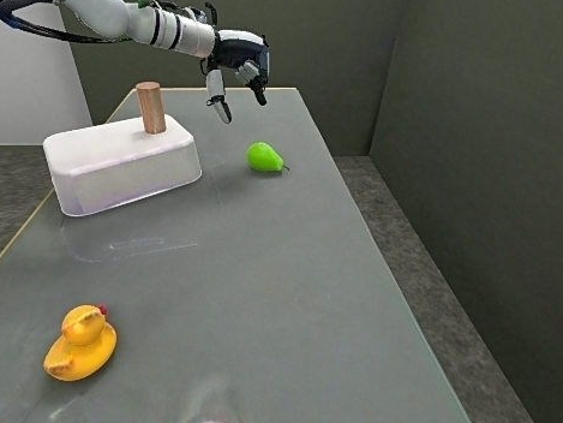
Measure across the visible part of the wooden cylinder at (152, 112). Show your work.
Real size ≈ 10.6 cm
Edge pixels: (146, 81), (157, 133)
Size in pixels = √((157 − 146)² + (133 − 81)²) = 53 px
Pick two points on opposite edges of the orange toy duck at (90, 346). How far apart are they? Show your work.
Real size ≈ 5.9 cm
Edge pixels: (62, 333), (110, 356)
Size in pixels = √((110 − 62)² + (356 − 333)²) = 53 px
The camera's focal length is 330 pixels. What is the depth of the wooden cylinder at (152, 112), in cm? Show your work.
Distance from the camera = focal length × real size / size in pixels = 330 × 10.6 / 53 = 66.0 cm
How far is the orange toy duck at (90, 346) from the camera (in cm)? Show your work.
Distance from the camera = focal length × real size / size in pixels = 330 × 5.9 / 53 = 36.7 cm
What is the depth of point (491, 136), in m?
1.21
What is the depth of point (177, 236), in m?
0.58
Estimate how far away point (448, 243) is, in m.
1.48
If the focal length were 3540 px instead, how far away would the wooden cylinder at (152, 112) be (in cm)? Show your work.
Distance from the camera = focal length × real size / size in pixels = 3540 × 10.6 / 53 = 708.0 cm
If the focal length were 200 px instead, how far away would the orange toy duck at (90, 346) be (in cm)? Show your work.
Distance from the camera = focal length × real size / size in pixels = 200 × 5.9 / 53 = 22.3 cm
